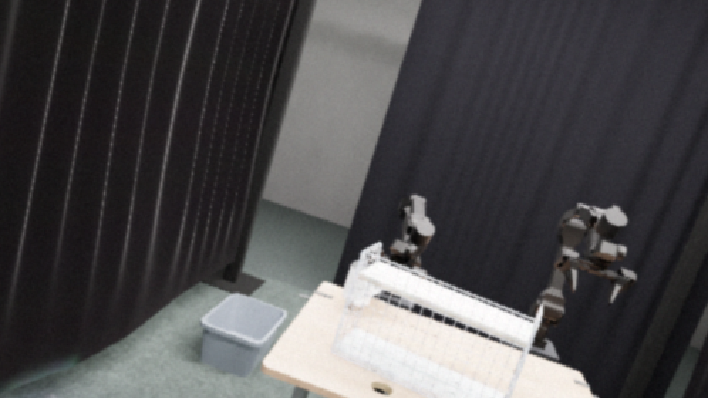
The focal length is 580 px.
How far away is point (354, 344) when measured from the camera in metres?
1.361

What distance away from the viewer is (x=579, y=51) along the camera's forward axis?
9.457 ft

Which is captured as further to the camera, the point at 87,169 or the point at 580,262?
the point at 87,169

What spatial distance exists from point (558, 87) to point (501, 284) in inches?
42.45

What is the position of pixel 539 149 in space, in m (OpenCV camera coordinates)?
(0.963, -0.254, 2.987)

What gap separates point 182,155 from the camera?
2200 mm

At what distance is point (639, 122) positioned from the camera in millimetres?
2886

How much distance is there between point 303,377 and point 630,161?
2352mm

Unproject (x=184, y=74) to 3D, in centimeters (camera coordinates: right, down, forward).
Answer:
(-61.1, -44.8, 208.2)

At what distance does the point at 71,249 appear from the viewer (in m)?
1.715

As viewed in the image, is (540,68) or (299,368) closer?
(299,368)

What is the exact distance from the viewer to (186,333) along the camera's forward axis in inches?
100.50

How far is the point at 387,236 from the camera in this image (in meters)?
3.176

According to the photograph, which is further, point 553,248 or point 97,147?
point 553,248

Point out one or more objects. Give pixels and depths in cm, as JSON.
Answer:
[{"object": "wire rack", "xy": [420, 292], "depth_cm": 127.9}]

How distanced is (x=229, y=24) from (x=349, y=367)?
1.561 metres

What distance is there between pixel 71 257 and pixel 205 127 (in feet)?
2.742

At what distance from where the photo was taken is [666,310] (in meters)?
2.838
